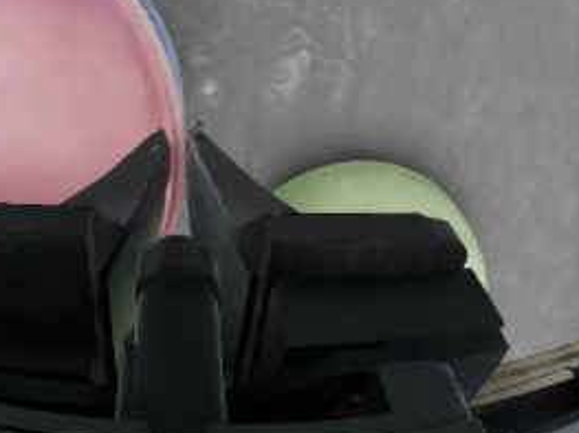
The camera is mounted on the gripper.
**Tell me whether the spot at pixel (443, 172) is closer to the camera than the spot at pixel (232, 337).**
No

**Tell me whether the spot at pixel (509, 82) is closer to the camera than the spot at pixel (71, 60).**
No

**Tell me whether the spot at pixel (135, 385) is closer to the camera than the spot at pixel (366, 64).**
Yes

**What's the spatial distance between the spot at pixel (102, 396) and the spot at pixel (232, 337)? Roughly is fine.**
0.03 meters

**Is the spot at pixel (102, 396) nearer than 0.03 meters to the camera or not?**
No

